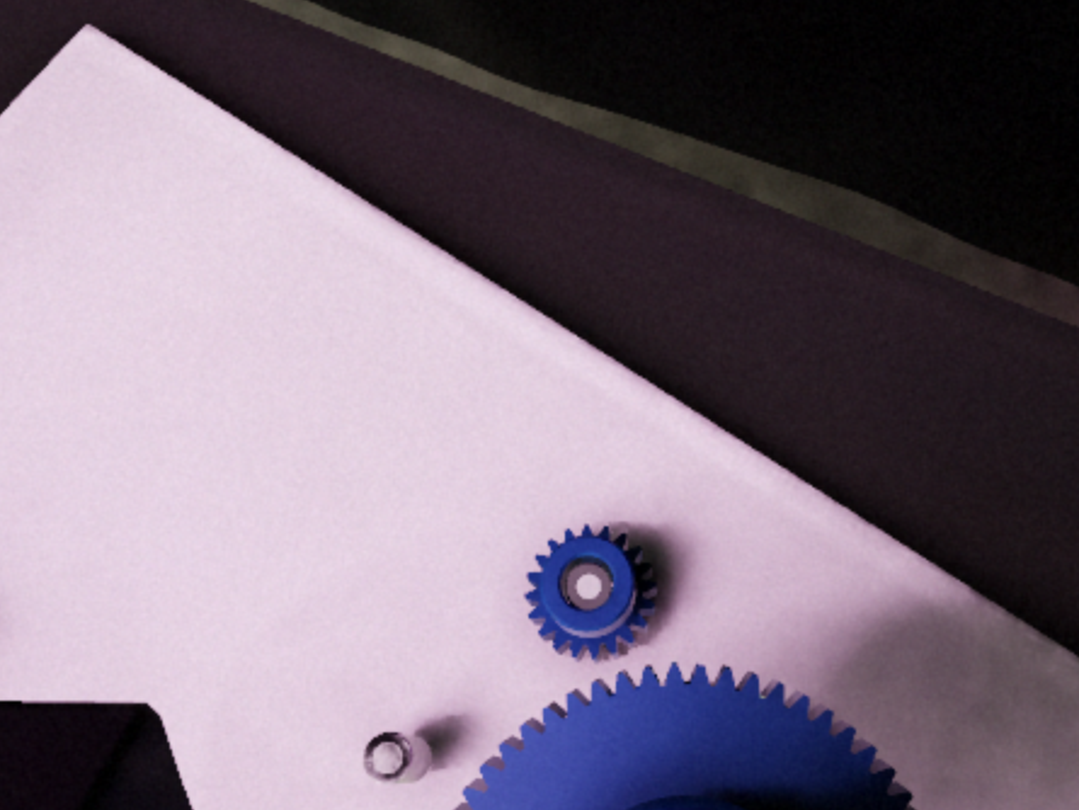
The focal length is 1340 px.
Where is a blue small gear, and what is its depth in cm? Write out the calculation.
Pixel: (636, 592)
Endpoints: (545, 640), (639, 545)
Apparent size = sqrt((639 - 545)^2 + (640 - 545)^2) = 134 px
Real size ≈ 2.2 cm
Distance = focal length * real size / apparent size = 1340 * 2.2 / 134 = 22.0 cm
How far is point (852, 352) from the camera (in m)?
0.258
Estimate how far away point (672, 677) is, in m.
0.160
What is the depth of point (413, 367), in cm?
25.0
